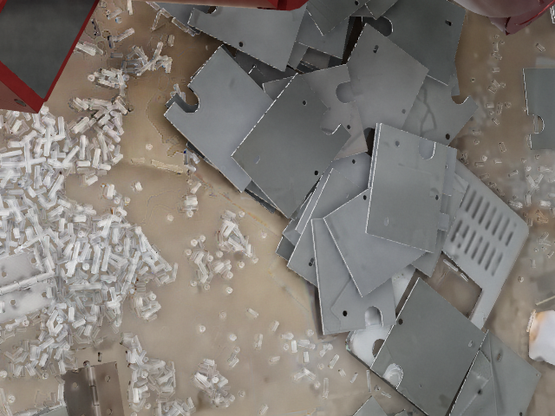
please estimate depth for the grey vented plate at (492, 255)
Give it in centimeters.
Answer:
roughly 100 centimeters
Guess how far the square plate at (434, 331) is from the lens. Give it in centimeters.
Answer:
roughly 97 centimeters
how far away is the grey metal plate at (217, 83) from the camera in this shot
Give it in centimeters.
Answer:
roughly 88 centimeters
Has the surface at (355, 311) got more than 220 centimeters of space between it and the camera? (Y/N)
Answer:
N
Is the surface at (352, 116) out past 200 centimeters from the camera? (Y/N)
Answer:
N
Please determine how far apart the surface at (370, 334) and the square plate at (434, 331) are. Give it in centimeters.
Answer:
roughly 5 centimeters
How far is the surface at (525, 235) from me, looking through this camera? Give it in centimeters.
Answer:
roughly 102 centimeters
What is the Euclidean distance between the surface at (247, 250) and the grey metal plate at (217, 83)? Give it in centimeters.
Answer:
roughly 11 centimeters
